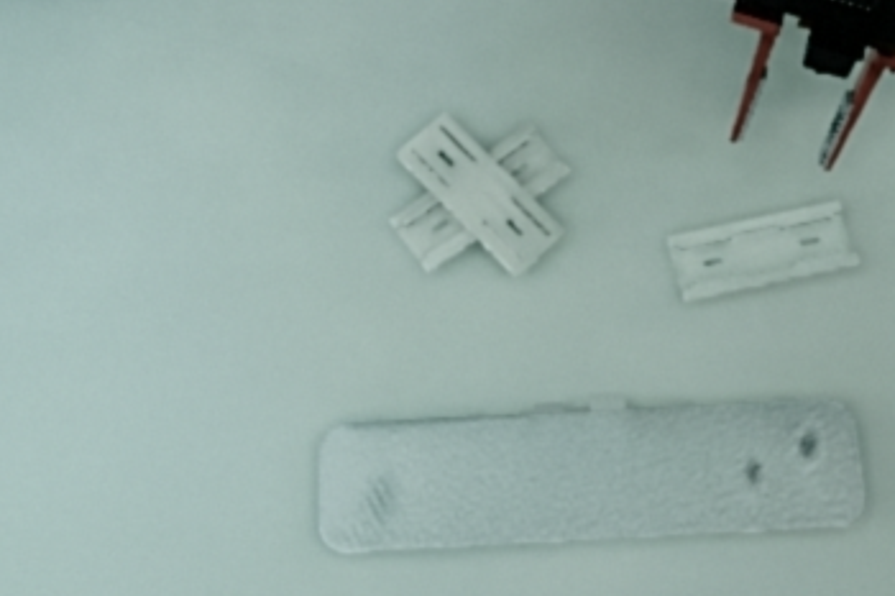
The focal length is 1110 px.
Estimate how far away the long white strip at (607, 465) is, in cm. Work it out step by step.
Physical size ≈ 30.4 cm
Edge pixels: (320, 480), (859, 452)
Apparent size = √((859 − 320)² + (480 − 452)²) = 540 px
Distance from the camera = focal length × physical size ÷ apparent size = 1110 × 30.4 ÷ 540 = 62.5 cm
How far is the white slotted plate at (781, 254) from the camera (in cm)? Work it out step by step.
Physical size ≈ 10.7 cm
Edge pixels: (675, 269), (846, 232)
Apparent size = √((846 − 675)² + (269 − 232)²) = 175 px
Distance from the camera = focal length × physical size ÷ apparent size = 1110 × 10.7 ÷ 175 = 67.9 cm
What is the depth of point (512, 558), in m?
0.621
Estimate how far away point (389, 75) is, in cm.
70.7
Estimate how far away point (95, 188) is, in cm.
68.5
